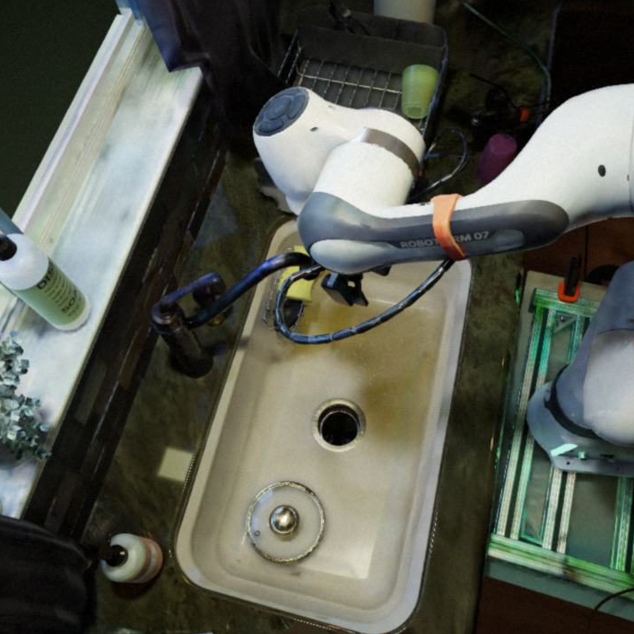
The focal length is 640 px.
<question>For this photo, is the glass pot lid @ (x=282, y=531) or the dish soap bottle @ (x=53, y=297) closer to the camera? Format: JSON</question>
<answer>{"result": "dish soap bottle"}</answer>
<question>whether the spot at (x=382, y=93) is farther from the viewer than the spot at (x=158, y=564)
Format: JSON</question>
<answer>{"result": true}</answer>
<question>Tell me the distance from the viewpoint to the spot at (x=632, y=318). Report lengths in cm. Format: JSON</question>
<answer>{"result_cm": 80.4}</answer>
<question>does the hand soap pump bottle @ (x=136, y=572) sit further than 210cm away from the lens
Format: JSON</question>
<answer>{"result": false}</answer>
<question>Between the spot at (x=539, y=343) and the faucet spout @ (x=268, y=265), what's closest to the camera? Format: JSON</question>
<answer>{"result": "faucet spout @ (x=268, y=265)"}</answer>
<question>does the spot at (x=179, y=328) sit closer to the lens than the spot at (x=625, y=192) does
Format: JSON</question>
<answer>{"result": false}</answer>
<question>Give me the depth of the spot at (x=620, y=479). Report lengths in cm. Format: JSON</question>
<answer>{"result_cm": 113.0}</answer>
